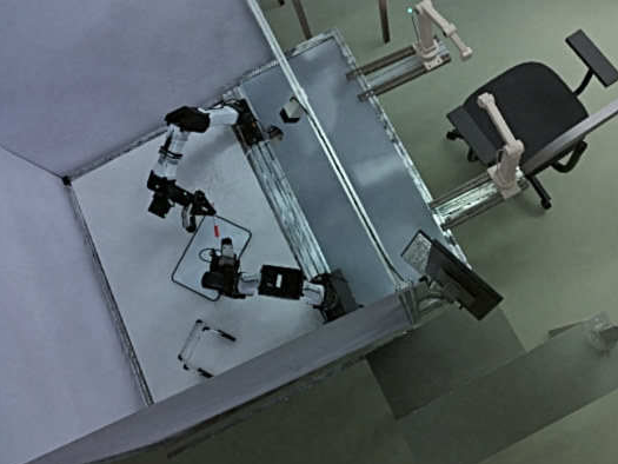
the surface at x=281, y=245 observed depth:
2.19 m.
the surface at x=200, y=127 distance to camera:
1.94 m.
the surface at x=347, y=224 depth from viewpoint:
2.14 m.
